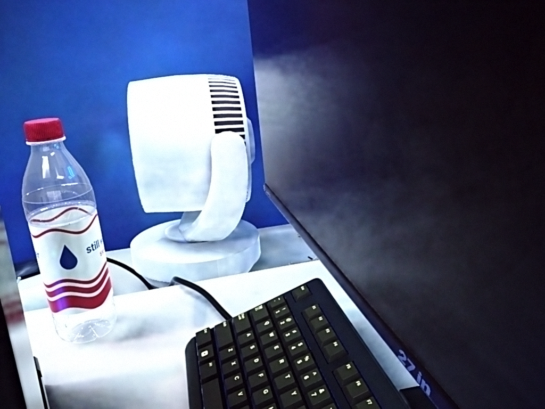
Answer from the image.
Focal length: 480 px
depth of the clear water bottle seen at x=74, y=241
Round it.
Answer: approx. 0.46 m
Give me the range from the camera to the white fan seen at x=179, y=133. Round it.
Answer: approx. 0.62 m
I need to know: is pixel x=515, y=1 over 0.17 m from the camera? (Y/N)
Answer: N
